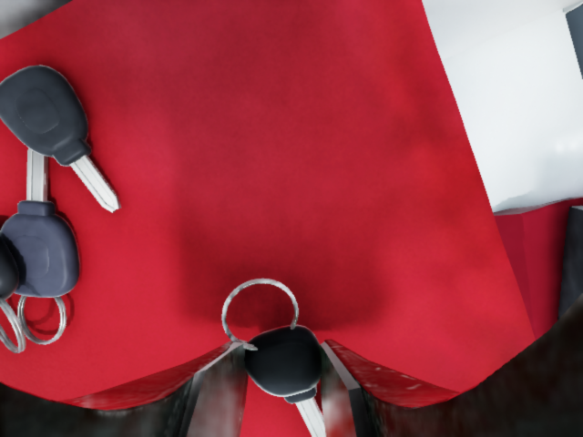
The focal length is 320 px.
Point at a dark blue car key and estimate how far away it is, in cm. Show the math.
Location: (45, 269)
Opposite edges: (26, 183), (59, 336)
Apparent span = √((59 - 26)² + (336 - 183)²) = 157 px
True span ≈ 6.1 cm
Distance = focal length · true span / apparent span = 320 · 6.1 / 157 = 12.4 cm
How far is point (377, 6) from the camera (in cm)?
10.7
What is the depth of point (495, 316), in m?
0.12
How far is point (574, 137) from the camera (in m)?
0.66
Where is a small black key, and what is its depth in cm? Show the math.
Location: (297, 349)
Opposite edges: (251, 377), (318, 341)
Apparent span = √((318 - 251)² + (377 - 341)²) = 76 px
True span ≈ 2.6 cm
Distance = focal length · true span / apparent span = 320 · 2.6 / 76 = 10.9 cm
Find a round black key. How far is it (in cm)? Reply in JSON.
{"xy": [60, 133], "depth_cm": 11.4}
